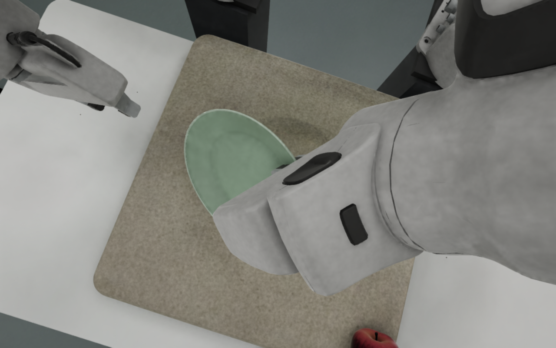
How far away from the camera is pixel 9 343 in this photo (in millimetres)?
1099

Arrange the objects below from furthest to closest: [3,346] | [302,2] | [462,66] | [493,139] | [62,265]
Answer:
[302,2] > [3,346] > [62,265] > [462,66] > [493,139]

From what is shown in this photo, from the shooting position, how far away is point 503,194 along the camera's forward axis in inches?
4.06

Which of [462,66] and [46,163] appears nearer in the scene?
[462,66]

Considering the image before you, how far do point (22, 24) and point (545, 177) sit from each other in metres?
0.409

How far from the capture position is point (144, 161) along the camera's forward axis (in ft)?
1.596

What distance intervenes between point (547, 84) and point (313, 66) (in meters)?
1.362

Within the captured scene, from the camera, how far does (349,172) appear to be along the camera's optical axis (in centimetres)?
15.0

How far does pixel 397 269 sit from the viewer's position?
48.3 cm

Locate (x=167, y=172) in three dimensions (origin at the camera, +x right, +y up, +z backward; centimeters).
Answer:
(-17.5, 0.2, -48.2)

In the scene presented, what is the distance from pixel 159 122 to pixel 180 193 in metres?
0.125

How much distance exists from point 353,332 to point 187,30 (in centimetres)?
136.9

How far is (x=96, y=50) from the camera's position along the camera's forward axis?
0.564m

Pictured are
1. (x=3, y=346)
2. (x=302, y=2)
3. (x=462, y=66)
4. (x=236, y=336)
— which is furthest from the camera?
(x=302, y=2)

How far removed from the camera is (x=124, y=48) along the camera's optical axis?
569 mm

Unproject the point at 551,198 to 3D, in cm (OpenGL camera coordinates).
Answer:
(8.3, -0.7, -9.2)

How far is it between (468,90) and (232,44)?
1.562 ft

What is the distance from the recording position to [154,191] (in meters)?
0.476

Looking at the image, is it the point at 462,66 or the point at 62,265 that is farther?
the point at 62,265

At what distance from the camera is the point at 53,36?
0.915 feet

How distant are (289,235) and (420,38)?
61.2 centimetres

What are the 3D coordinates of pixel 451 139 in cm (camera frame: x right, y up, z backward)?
(7.1, 1.4, -12.4)
